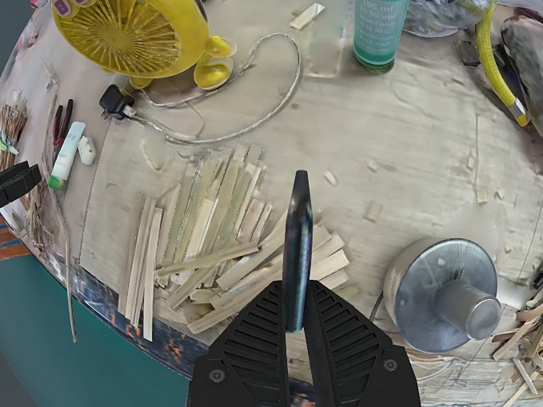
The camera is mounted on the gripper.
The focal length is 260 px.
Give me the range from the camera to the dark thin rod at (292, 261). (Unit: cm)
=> 9.6 cm
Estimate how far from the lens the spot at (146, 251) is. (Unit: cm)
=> 29.8 cm
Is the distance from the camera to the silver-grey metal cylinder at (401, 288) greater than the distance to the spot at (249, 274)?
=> no
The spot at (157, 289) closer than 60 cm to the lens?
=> yes
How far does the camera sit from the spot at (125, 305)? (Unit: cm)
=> 30.2 cm
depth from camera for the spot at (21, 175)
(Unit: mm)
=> 245 mm
